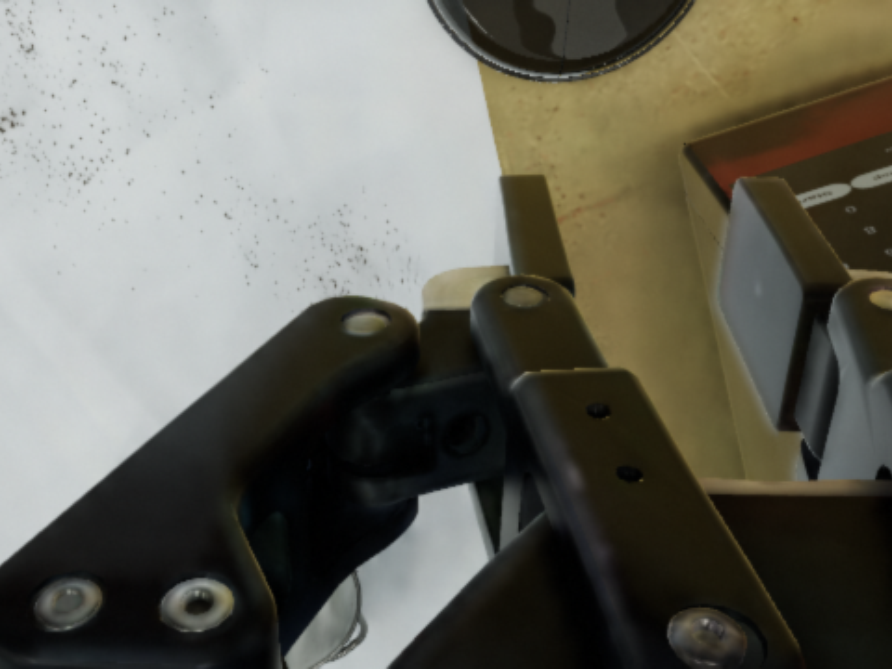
Along the gripper's pointing direction, the point at <757, 173> lies ahead of the fingertips by 23.7 centimeters.
For the fingertips to be even with the point at <368, 246>, the arm must advance 30.1 centimeters.
To face the point at <368, 246> head-on, the hand should translate 5.6 centimeters left and 14.8 centimeters down.
